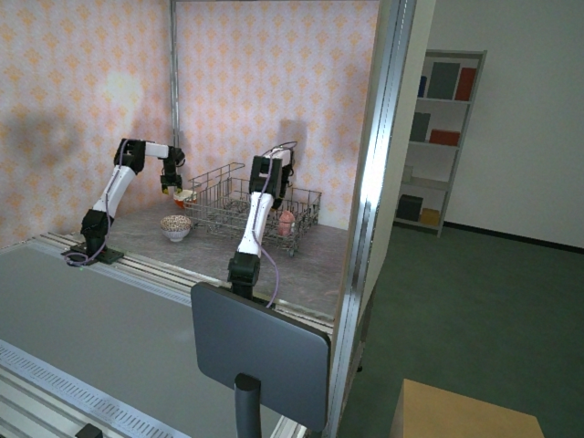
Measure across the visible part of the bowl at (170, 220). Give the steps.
True span ≈ 11.6 cm
Opposite edges: (160, 223), (190, 223)
Span in pixels = 190 − 160 = 30 px
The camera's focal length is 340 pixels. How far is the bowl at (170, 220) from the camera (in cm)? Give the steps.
Distance = focal length × true span / span in pixels = 340 × 11.6 / 30 = 131.5 cm
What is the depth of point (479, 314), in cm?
246.1
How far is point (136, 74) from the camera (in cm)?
159.4
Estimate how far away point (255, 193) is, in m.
1.053
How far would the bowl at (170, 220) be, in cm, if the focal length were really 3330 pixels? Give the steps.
Distance = focal length × true span / span in pixels = 3330 × 11.6 / 30 = 1287.6 cm
